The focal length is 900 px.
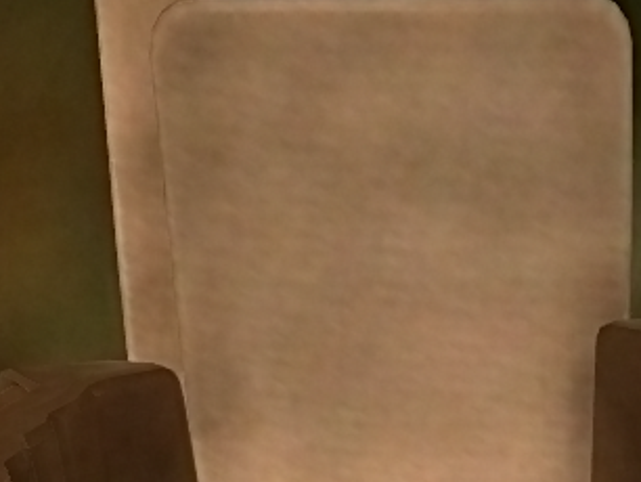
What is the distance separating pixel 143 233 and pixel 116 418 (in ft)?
0.126

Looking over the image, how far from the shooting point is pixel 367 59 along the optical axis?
0.330 ft

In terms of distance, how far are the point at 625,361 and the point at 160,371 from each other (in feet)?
0.159

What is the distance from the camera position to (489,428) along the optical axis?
11.4 cm

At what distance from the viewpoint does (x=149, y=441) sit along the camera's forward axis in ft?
0.301

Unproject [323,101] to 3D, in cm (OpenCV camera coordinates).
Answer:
(0.1, -1.6, 10.3)

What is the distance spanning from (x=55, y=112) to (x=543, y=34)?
0.096m

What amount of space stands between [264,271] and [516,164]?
33 mm

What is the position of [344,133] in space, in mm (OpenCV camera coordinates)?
(3, -12, 104)

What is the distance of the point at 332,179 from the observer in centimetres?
10.6

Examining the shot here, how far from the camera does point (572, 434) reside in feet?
0.370

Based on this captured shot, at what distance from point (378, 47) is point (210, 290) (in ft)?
0.118

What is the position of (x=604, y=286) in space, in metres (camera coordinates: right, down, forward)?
(0.035, 0.005, 0.106)

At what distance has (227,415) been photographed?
11.8cm

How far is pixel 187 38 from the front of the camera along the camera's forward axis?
0.103 metres

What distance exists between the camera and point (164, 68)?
104 mm

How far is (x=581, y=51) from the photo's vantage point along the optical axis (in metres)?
0.097

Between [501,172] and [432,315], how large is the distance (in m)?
0.020
